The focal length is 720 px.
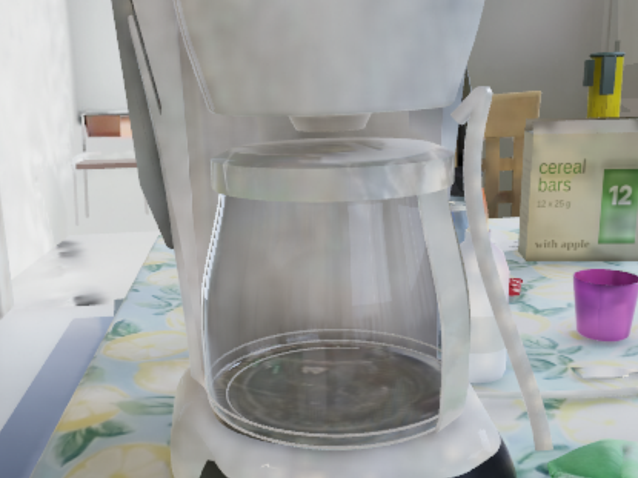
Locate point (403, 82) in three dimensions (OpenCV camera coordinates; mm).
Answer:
(37, -68, 317)

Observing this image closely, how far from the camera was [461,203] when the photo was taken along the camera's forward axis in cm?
62.2

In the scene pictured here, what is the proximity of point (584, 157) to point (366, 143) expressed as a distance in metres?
0.57

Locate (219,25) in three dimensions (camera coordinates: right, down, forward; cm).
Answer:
(-4.4, -9.3, 31.2)

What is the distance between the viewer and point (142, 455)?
0.45 metres

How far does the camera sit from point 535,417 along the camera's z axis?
36.4 cm

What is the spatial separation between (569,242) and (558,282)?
100mm

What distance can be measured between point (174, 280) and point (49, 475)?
17.05 inches

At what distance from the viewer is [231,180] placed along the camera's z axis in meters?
0.34

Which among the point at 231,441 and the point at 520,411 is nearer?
the point at 231,441

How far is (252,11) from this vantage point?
0.30 metres

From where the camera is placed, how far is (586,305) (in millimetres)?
625

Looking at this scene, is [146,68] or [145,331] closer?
[146,68]

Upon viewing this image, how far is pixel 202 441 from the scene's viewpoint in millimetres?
374

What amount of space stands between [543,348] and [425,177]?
1.107ft

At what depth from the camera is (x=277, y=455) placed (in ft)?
1.12

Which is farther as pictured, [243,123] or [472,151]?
[243,123]
